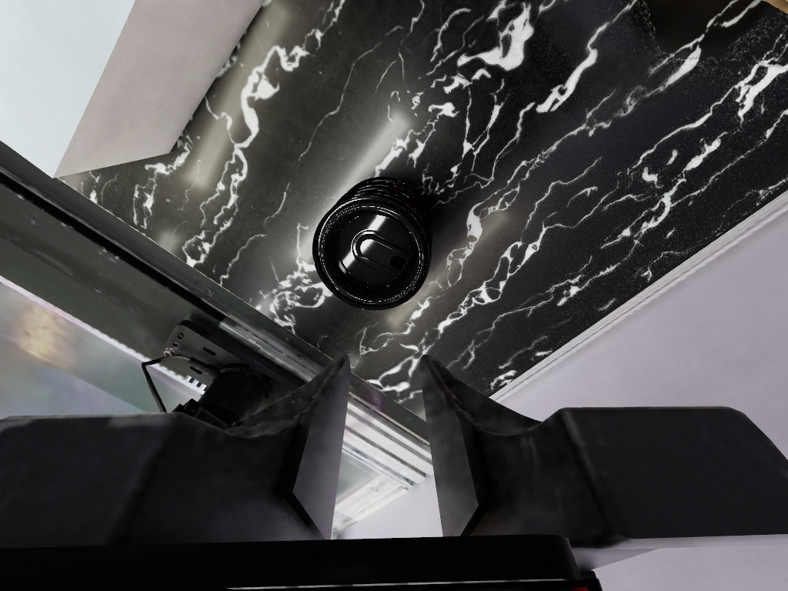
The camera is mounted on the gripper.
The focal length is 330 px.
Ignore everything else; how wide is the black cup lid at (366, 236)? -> About 9.2cm across.
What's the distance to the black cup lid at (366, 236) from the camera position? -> Roughly 25.9cm.
